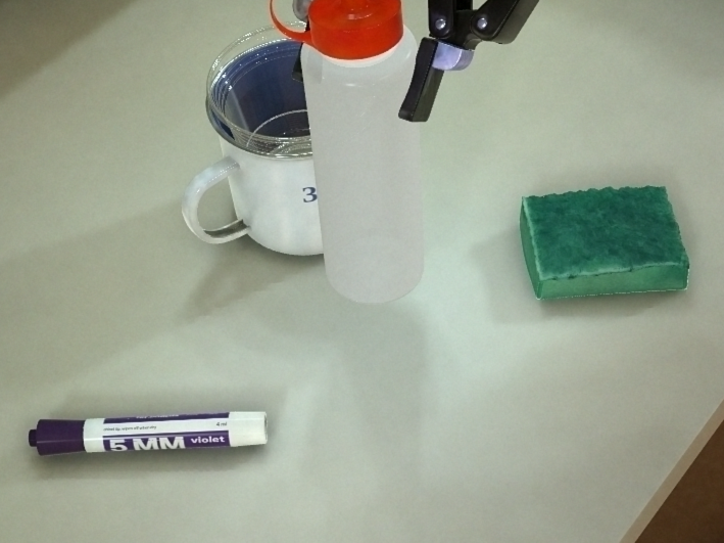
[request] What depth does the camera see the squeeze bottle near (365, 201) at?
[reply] ~595 millimetres
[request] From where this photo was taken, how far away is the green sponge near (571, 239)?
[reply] ~686 millimetres
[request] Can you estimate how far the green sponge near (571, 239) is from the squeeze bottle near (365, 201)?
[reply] ~149 millimetres
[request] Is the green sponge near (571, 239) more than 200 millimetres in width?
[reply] no
